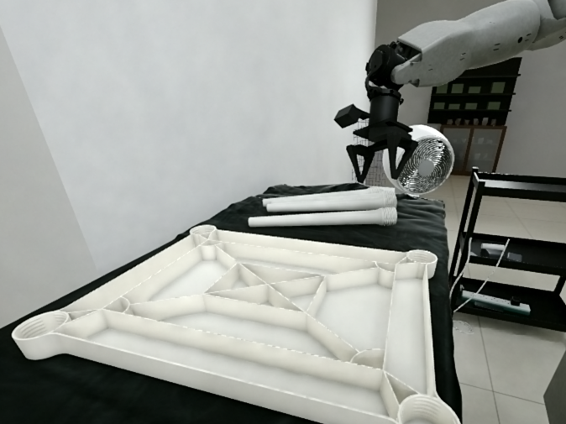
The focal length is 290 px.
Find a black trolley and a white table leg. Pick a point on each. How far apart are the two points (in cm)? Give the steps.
Black trolley: at (549, 309), depth ~ 153.8 cm
White table leg: at (333, 206), depth ~ 94.2 cm
Difference in the image plane ~ 124.5 cm
Depth difference = 153.8 - 94.2 = 59.6 cm
Straight-line distance = sqrt(difference in the image plane**2 + depth difference**2) = sqrt(124.5**2 + 59.6**2) = 138.0 cm
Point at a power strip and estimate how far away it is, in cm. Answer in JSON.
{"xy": [499, 304], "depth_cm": 152.8}
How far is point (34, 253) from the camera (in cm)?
64.2
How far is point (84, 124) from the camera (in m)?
0.533
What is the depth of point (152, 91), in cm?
65.1
